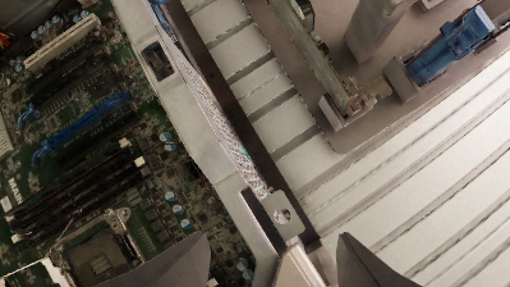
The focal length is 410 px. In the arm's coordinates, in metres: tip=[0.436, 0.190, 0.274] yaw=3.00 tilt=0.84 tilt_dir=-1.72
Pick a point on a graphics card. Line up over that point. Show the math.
Graphics card: at (294, 3)
Spot straight below the gripper: (280, 200)
Gap right in the image ≈ 0.010 m
Gap up in the image ≈ 0.144 m
Image right, in the arm's axes = (cos(yaw), sin(yaw)) = (cos(3.00), sin(3.00)) = (-0.990, 0.141)
Image up, in the arm's axes = (-sin(yaw), cos(yaw)) = (-0.141, -0.990)
Move = gap right × image right + gap up × image up = 0.010 × (-0.990, 0.141) + 0.144 × (-0.141, -0.990) = (-0.030, -0.141) m
Target = tip + move = (0.436, 0.190) + (-0.030, -0.141) = (0.406, 0.049) m
Distance to move = √((-0.030)² + (-0.141)²) = 0.144 m
Lined up already (within 0.02 m)? 0.144 ≥ 0.02, so no
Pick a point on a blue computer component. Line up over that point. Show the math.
Blue computer component: at (467, 33)
Spot straight below the gripper: (280, 200)
Gap right in the image ≈ 0.110 m
Gap up in the image ≈ 0.101 m
Image right, in the arm's axes = (cos(yaw), sin(yaw)) = (cos(3.00), sin(3.00)) = (-0.990, 0.141)
Image up, in the arm's axes = (-sin(yaw), cos(yaw)) = (-0.141, -0.990)
Move = gap right × image right + gap up × image up = 0.110 × (-0.990, 0.141) + 0.101 × (-0.141, -0.990) = (-0.123, -0.084) m
Target = tip + move = (0.436, 0.190) + (-0.123, -0.084) = (0.313, 0.106) m
Distance to move = √((-0.123)² + (-0.084)²) = 0.149 m
Lined up already (within 0.02 m)? 0.149 ≥ 0.02, so no
